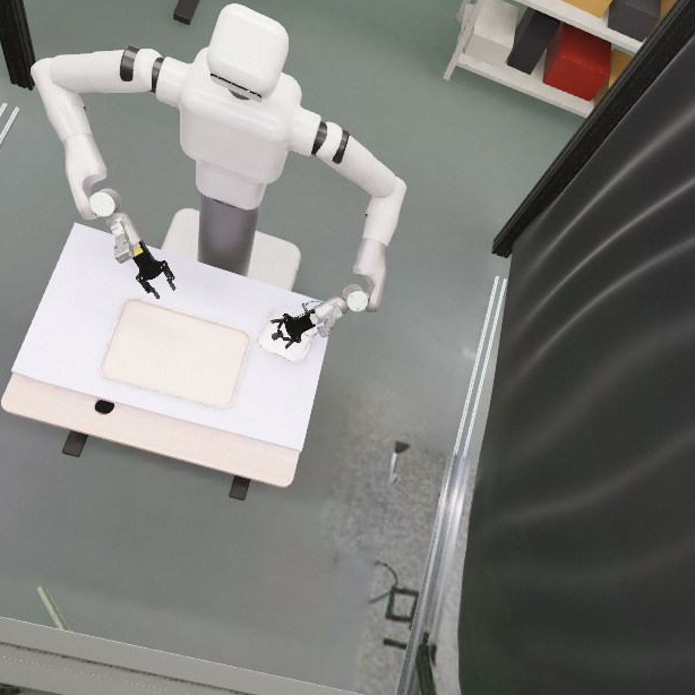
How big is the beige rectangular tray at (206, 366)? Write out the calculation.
Actual size ≈ 37.6 cm
Edge pixels: (111, 334), (242, 373)
Apparent size = √((242 - 111)² + (373 - 334)²) = 137 px
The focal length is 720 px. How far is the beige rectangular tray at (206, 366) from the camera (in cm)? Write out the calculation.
Distance = focal length × actual size / apparent size = 720 × 37.6 / 137 = 197.6 cm
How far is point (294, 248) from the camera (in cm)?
272.2
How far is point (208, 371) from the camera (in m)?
2.093
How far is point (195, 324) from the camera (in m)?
2.127
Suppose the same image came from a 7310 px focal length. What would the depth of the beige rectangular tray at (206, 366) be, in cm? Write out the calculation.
Distance = focal length × actual size / apparent size = 7310 × 37.6 / 137 = 2006.2 cm
